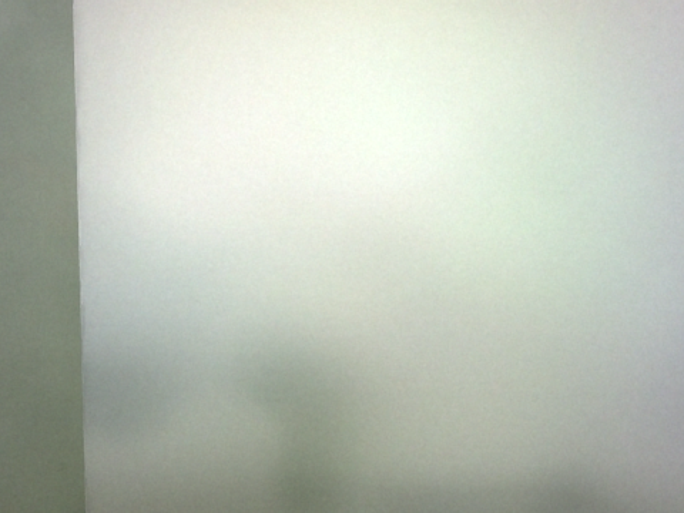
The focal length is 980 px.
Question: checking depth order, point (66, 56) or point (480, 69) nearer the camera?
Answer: point (480, 69)

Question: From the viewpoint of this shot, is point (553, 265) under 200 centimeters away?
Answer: yes

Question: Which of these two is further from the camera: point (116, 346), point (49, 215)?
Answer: point (49, 215)

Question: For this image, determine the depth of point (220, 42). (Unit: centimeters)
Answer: around 126 centimeters

